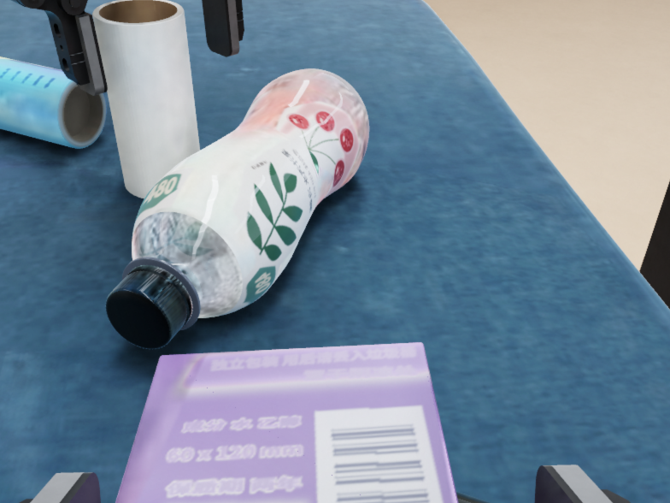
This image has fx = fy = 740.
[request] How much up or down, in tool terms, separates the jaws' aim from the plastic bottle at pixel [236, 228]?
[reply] Jog 1.8 in up.
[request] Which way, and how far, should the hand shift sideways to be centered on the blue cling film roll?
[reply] From here, 7.5 in to the left.
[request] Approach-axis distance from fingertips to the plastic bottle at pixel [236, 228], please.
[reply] That'd be 6.5 in.
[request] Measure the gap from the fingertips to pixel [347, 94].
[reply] The gap is 11.8 in.
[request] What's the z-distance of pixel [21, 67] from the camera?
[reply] That's 18.1 in.
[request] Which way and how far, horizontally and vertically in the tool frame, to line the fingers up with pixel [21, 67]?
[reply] Go 7.1 in to the left and 5.2 in up.
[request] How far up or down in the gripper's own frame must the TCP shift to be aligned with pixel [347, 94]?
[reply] In the tool frame, the vertical correction needed to align with pixel [347, 94] is 4.3 in up.
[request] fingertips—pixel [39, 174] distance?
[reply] Roughly 14.5 in.
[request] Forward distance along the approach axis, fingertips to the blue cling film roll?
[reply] 13.4 in ahead.
